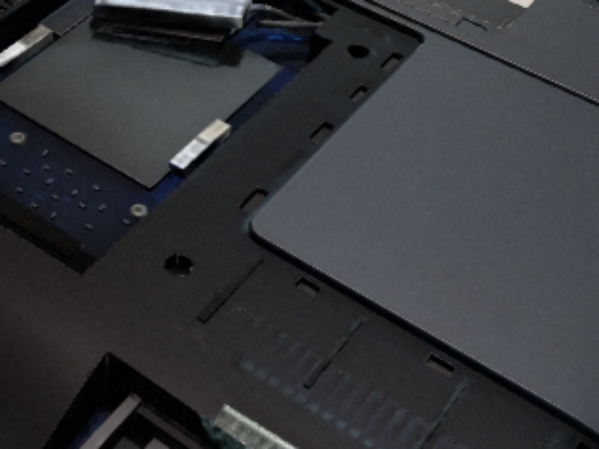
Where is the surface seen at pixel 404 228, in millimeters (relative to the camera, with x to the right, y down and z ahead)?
(23, 1, 254)

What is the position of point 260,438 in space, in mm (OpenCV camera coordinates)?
(-8, 41, 216)

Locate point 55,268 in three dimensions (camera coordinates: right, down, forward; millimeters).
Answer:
(-52, 10, 236)

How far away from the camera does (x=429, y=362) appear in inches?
9.32

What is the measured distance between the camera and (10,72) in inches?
11.47

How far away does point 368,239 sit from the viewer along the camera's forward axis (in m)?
0.251

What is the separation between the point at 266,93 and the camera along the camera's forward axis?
0.978 ft

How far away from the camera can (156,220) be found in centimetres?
24.9

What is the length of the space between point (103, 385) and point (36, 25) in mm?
122

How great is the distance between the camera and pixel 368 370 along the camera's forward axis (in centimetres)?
23.1

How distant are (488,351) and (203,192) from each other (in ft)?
0.235

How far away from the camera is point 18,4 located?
0.295 m

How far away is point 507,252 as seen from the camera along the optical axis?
254mm

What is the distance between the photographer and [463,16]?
1.011ft

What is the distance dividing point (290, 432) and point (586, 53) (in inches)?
5.60
